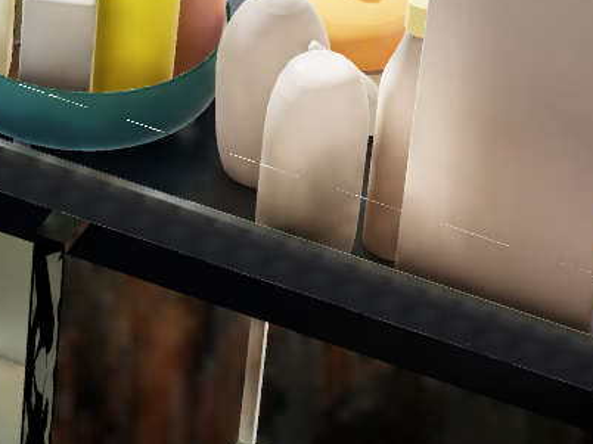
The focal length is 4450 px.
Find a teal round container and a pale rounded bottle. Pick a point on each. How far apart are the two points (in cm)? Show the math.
Teal round container: at (109, 121), depth ≈ 393.5 cm
Pale rounded bottle: at (325, 137), depth ≈ 378.7 cm
Gap across the image ≈ 18.8 cm
Depth gap = 393.5 - 378.7 = 14.8 cm
Straight-line distance = √(gap across the image² + depth gap²) = √(18.8² + 14.8²) = 23.9 cm
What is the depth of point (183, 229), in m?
3.873
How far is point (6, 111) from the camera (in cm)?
394.2
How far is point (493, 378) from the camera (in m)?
3.857
